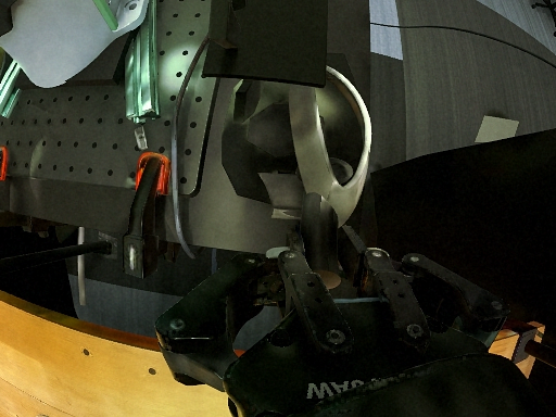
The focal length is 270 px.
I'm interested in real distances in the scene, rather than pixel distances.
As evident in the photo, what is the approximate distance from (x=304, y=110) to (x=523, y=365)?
0.493 metres

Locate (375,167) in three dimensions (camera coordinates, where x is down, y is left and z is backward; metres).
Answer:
(-0.176, -0.419, -1.127)

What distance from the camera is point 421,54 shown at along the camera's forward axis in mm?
1160

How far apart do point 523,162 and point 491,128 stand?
1186 mm

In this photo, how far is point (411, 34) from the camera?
1158 millimetres

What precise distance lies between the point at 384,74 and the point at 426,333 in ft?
4.436

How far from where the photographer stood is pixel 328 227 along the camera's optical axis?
15.9 cm

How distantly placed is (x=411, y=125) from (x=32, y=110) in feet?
4.363

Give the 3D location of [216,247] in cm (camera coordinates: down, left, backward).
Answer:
(3.5, 5.6, -24.4)

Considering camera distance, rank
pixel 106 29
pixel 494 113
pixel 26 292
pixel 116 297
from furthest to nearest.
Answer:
pixel 494 113
pixel 116 297
pixel 26 292
pixel 106 29

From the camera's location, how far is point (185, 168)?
0.755 feet

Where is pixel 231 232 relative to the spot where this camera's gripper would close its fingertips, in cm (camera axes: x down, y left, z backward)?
(0.3, 6.7, -7.5)

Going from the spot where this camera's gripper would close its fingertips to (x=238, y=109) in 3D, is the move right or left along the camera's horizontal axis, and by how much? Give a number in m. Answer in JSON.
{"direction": "left", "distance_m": 0.048}

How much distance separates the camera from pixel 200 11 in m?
0.232

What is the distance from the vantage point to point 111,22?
172 mm

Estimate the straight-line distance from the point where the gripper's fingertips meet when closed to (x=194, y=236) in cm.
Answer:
12.4

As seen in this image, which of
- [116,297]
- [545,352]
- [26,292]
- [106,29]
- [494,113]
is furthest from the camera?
[494,113]

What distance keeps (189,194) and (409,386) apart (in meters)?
0.224

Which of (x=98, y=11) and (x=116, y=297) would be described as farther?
(x=116, y=297)

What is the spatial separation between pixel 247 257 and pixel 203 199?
140 millimetres

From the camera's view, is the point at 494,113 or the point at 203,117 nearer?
the point at 203,117

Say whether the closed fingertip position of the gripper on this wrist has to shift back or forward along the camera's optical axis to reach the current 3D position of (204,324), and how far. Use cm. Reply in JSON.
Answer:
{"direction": "back", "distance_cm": 9.4}

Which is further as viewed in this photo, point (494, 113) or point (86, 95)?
point (494, 113)

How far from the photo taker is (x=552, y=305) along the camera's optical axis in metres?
0.282

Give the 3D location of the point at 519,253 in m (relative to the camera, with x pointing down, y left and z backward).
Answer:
(0.087, -0.469, -0.383)

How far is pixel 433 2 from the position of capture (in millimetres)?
1181

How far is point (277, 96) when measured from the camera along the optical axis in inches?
9.63
